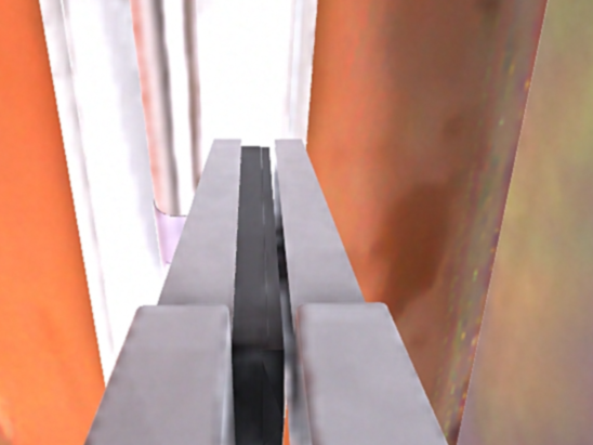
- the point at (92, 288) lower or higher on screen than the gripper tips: Lower
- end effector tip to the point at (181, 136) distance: 13 centimeters
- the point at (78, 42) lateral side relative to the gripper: Left
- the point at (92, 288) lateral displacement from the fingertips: Left: 9 centimeters
